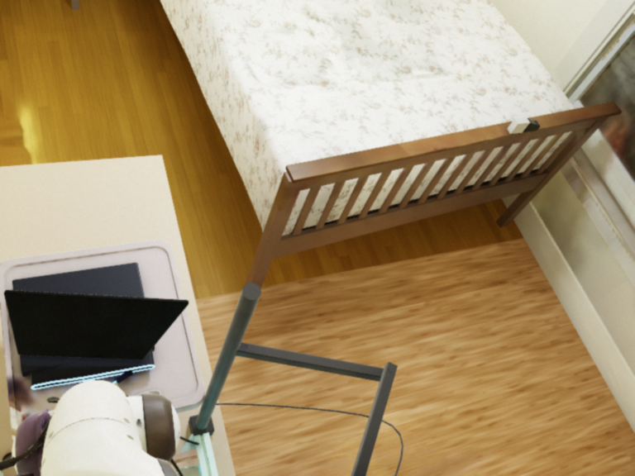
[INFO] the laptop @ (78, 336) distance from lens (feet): 4.2
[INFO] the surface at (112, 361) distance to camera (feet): 4.5
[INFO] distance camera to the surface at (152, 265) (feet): 5.0
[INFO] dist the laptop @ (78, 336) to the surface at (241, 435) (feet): 4.3
